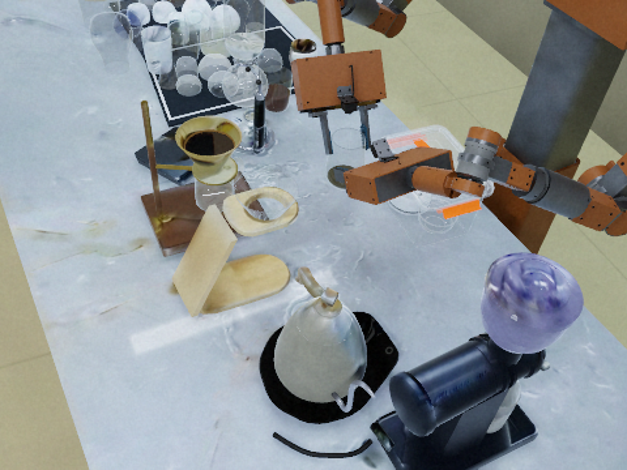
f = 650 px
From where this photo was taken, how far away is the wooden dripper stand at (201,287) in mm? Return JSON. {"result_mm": 1114}
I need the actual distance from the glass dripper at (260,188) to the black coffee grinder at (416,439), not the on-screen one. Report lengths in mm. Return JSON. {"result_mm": 478}
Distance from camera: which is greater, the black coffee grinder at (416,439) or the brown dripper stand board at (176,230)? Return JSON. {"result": "brown dripper stand board"}
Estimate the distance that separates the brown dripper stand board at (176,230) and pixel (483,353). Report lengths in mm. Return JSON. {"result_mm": 653}
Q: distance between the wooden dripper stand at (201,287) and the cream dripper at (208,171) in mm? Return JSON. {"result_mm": 208}
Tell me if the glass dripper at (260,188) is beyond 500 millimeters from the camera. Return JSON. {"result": true}
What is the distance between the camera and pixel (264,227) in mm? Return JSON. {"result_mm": 1063}
